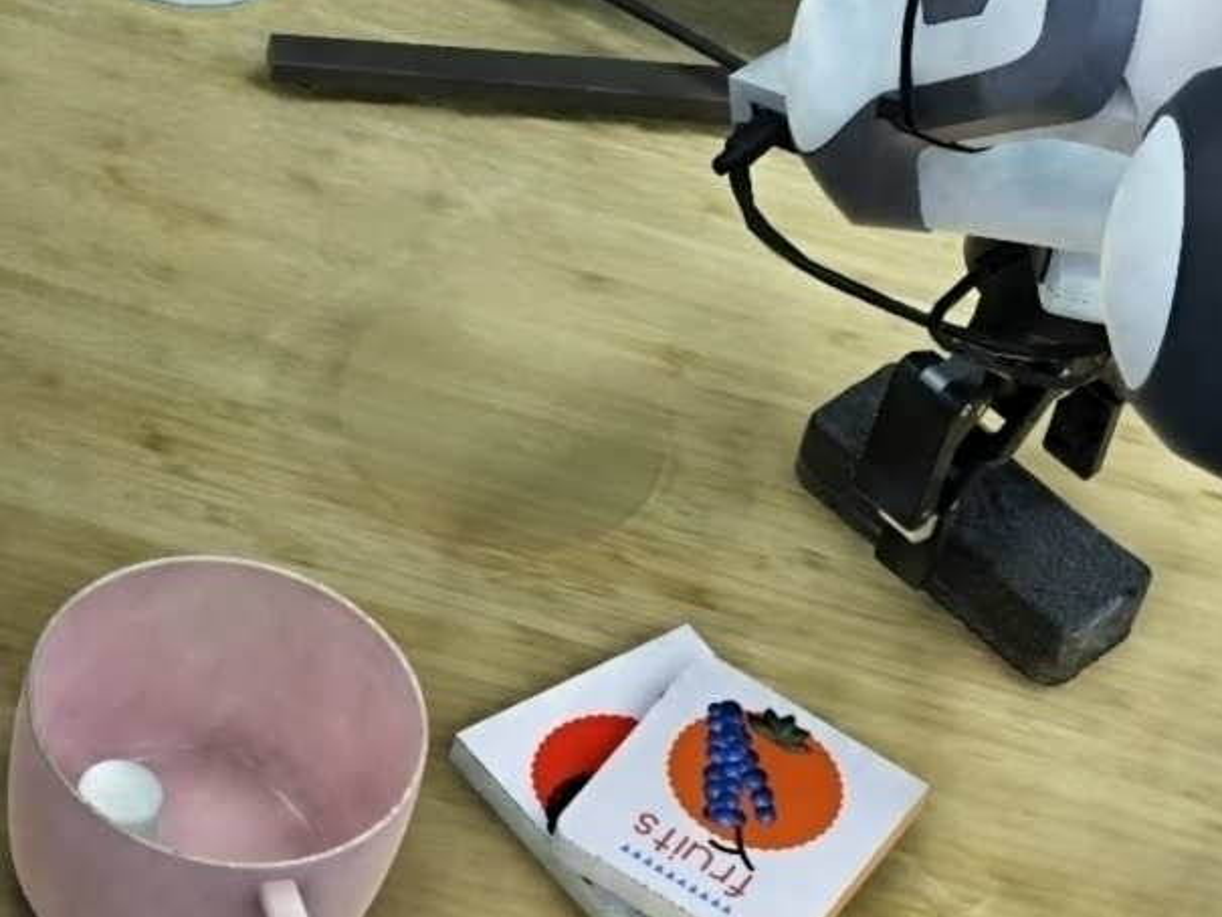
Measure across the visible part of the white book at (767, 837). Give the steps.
True span ≈ 9.2 cm
Opposite edges: (618, 747), (856, 892)
Apparent span = √((856 - 618)² + (892 - 747)²) = 279 px
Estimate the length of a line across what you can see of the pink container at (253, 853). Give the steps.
True span ≈ 12.5 cm
Opposite edges: (20, 694), (393, 860)
Apparent span = √((393 - 20)² + (860 - 694)²) = 408 px
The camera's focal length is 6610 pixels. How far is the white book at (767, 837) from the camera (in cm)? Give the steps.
Depth = focal length × true span / apparent span = 6610 × 9.2 / 279 = 218.0 cm
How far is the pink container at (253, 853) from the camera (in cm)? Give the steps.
Depth = focal length × true span / apparent span = 6610 × 12.5 / 408 = 202.5 cm
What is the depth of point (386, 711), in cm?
209.5
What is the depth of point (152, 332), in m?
2.264
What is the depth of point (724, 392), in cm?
231.5
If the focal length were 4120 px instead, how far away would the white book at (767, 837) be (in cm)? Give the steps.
Depth = focal length × true span / apparent span = 4120 × 9.2 / 279 = 135.9 cm
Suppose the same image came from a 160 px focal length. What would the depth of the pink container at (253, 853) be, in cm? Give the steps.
Depth = focal length × true span / apparent span = 160 × 12.5 / 408 = 4.9 cm
